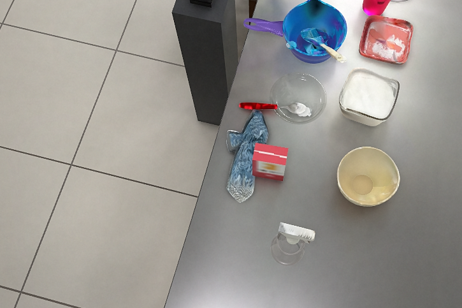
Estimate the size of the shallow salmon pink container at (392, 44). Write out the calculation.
Actual size ≈ 12.9 cm
Endpoints: (362, 33), (409, 44)
Size in the image = sqrt((409 - 362)^2 + (44 - 33)^2) = 48 px
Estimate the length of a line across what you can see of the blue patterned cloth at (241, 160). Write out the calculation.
Actual size ≈ 23.3 cm
Endpoints: (234, 198), (252, 110)
Size in the image = sqrt((252 - 234)^2 + (198 - 110)^2) = 90 px
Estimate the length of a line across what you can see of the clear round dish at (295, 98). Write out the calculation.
Actual size ≈ 14.6 cm
Endpoints: (269, 98), (326, 98)
Size in the image = 326 - 269 = 57 px
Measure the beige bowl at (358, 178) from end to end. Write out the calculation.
Actual size ≈ 14.7 cm
Endpoints: (340, 190), (394, 163)
Size in the image = sqrt((394 - 340)^2 + (190 - 163)^2) = 60 px
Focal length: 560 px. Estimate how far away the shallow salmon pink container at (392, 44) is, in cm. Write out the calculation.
Distance = focal length * actual size / size in the image = 560 * 12.9 / 48 = 150.5 cm
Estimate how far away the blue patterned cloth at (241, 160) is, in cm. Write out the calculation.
Distance = focal length * actual size / size in the image = 560 * 23.3 / 90 = 145.0 cm
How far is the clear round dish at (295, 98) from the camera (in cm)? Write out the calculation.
Distance = focal length * actual size / size in the image = 560 * 14.6 / 57 = 143.4 cm
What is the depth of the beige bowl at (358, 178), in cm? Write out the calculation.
Distance = focal length * actual size / size in the image = 560 * 14.7 / 60 = 137.2 cm
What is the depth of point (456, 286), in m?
1.282
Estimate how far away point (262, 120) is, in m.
1.412
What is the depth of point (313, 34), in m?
1.486
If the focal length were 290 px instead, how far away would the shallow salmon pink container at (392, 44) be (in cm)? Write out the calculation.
Distance = focal length * actual size / size in the image = 290 * 12.9 / 48 = 77.9 cm
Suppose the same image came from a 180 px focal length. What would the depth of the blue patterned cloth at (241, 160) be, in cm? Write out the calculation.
Distance = focal length * actual size / size in the image = 180 * 23.3 / 90 = 46.6 cm
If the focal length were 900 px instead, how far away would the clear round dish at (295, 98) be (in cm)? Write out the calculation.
Distance = focal length * actual size / size in the image = 900 * 14.6 / 57 = 230.5 cm
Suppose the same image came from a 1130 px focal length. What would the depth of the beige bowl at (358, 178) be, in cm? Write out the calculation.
Distance = focal length * actual size / size in the image = 1130 * 14.7 / 60 = 276.9 cm
